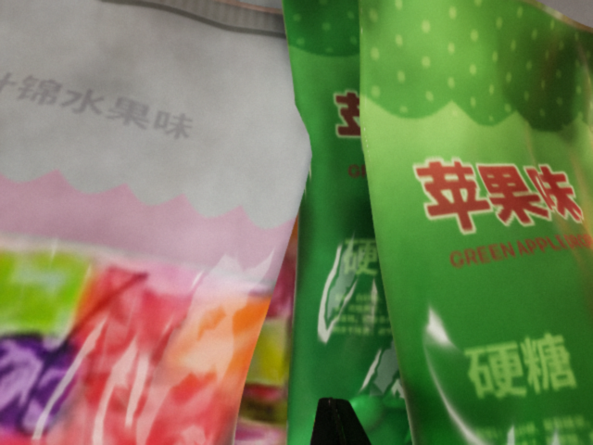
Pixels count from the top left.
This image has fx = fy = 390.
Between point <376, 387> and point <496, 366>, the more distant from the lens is point <376, 387>.
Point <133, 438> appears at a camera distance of 10.5 cm.
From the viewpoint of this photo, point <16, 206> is 10.5 cm away.
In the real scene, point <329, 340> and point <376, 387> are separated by 1.9 cm, point to point.
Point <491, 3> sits 11.4 cm from the camera.
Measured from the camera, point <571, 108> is 13.7 cm away.
